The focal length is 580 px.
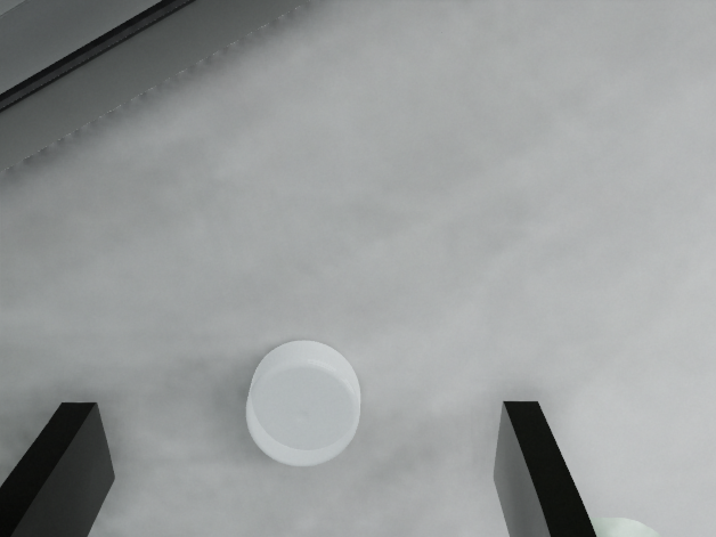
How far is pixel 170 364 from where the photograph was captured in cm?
13.6

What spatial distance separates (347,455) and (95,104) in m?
0.098

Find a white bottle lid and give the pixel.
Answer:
(320, 381)

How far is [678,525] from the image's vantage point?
0.493ft

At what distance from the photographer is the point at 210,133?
11.9 cm

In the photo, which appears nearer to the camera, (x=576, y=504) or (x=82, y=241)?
(x=576, y=504)

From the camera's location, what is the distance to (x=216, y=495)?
0.486ft

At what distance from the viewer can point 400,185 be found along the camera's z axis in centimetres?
12.2

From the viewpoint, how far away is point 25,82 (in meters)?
0.068

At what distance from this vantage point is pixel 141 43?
0.072 metres

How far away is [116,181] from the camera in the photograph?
122 millimetres

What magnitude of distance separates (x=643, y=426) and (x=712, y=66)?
3.23 inches

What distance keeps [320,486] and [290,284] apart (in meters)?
0.054

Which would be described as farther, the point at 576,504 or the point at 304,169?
the point at 304,169

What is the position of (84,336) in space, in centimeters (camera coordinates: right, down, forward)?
(-6.3, 1.6, 13.4)

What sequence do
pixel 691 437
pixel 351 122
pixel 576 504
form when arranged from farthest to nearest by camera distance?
1. pixel 691 437
2. pixel 351 122
3. pixel 576 504

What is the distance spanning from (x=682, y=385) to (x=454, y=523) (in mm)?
65

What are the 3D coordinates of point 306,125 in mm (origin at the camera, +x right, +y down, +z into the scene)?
(-11, -29, 119)
